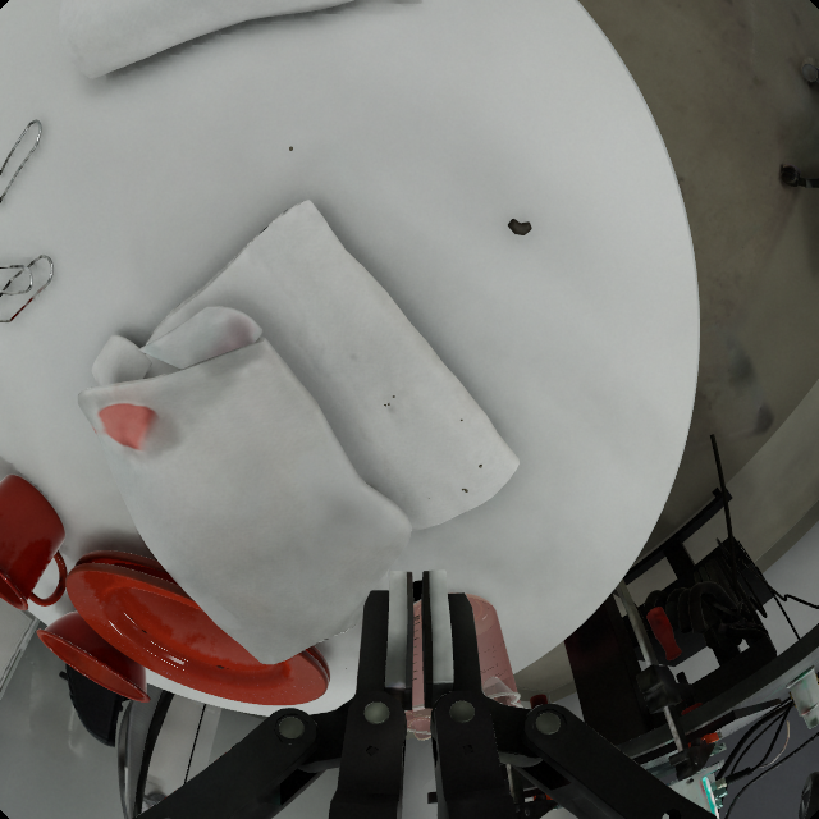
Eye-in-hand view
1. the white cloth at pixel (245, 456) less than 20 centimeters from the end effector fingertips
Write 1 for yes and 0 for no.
1
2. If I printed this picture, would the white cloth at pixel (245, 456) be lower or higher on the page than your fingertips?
higher
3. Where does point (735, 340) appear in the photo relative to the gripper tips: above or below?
above
